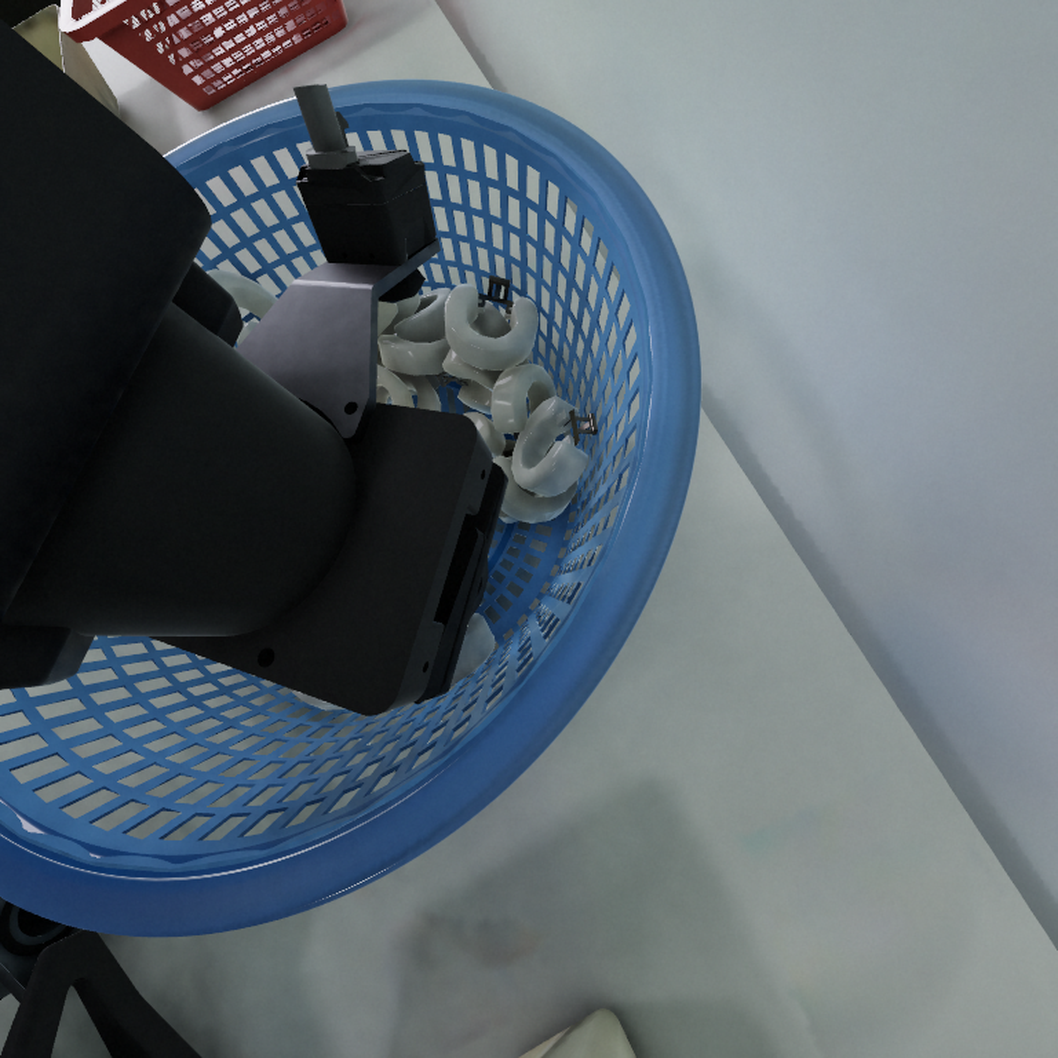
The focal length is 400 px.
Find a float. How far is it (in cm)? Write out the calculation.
Position in the image: (531, 442)
Endpoints: (532, 491), (573, 406)
Apparent size = sqrt((573 - 532)^2 + (491 - 406)^2) = 94 px
Actual size: about 4.1 cm
Distance from the camera = focal length * actual size / apparent size = 400 * 4.1 / 94 = 17.4 cm
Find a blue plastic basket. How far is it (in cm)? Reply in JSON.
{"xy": [423, 801], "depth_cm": 8.3}
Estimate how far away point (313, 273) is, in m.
0.110
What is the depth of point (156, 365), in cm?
5.0
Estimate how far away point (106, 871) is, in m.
0.092
